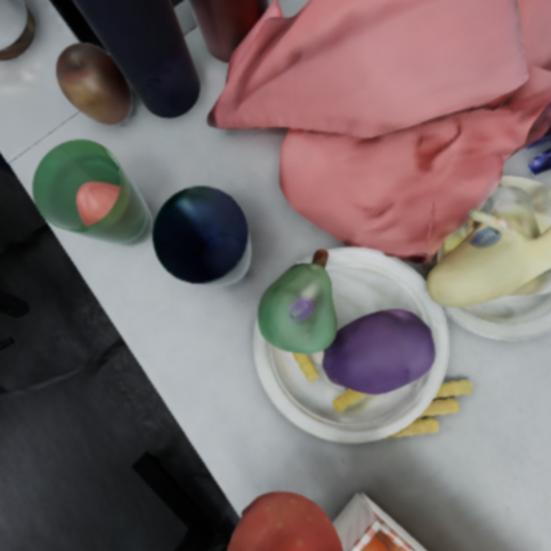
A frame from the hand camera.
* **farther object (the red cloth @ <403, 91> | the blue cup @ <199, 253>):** the blue cup
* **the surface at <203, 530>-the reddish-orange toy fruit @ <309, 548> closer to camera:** the reddish-orange toy fruit @ <309, 548>
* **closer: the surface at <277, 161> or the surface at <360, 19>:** the surface at <360, 19>
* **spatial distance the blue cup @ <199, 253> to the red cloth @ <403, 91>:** 22.0 centimetres
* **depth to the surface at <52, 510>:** 111.8 centimetres
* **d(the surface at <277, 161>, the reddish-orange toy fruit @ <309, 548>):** 32.8 centimetres
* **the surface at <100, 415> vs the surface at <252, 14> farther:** the surface at <100, 415>
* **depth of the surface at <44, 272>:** 132.8 centimetres
